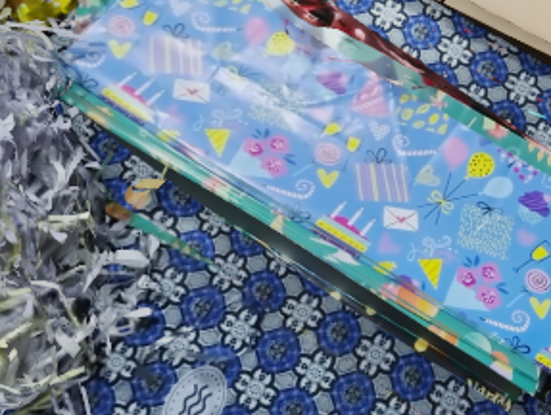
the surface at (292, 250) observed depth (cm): 88
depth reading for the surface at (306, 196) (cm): 88
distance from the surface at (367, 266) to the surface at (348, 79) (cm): 19
